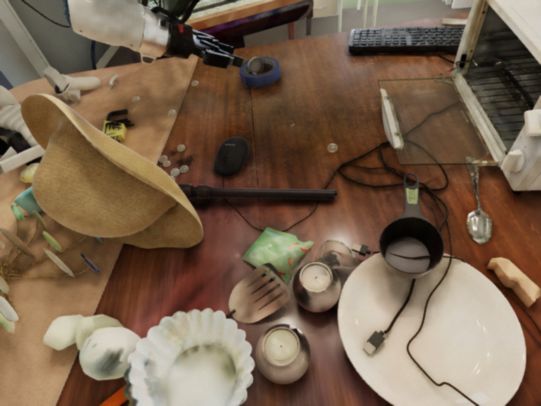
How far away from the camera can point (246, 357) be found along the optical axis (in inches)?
17.01

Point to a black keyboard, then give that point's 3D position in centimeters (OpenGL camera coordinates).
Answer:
(386,40), at (31.2, 43.7, -92.0)

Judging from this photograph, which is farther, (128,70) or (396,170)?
(128,70)

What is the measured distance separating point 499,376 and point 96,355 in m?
0.478

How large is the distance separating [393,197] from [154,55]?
1.830 ft

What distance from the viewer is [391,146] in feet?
2.268

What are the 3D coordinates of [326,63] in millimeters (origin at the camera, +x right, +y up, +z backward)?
(152, 377, -925)

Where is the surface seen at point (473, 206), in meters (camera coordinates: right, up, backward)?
(0.342, -0.005, -0.576)

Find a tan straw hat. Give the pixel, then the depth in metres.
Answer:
(79, 187), 0.475 metres

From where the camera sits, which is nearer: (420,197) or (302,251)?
(302,251)

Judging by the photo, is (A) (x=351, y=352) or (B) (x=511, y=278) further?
(B) (x=511, y=278)

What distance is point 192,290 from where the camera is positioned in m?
0.539

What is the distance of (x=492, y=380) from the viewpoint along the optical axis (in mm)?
401

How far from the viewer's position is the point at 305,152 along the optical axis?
0.710 meters

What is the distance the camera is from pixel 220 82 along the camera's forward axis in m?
0.930

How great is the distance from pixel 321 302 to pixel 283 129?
43.4cm

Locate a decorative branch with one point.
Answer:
[5,315]

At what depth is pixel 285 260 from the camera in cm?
53.1

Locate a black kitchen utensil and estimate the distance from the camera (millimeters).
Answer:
(417,228), 499 millimeters

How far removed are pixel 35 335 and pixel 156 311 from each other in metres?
0.187

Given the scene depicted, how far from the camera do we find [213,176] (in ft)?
2.289

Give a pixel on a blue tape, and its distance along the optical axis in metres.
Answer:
(246, 81), 0.889 metres
